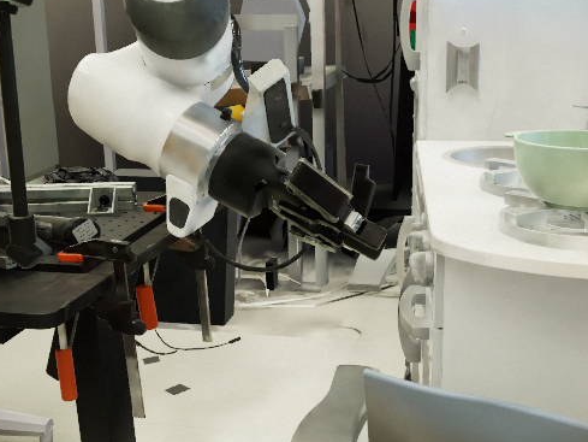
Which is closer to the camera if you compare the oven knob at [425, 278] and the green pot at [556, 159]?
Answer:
The green pot.
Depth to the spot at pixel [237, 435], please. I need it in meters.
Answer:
2.233 m.
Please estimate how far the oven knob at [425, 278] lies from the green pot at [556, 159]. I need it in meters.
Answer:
0.179 m.
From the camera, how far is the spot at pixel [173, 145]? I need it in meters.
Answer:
0.839 m.
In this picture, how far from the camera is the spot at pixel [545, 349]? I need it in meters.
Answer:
0.765 m.
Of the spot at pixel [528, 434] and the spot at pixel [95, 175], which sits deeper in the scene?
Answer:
The spot at pixel [95, 175].
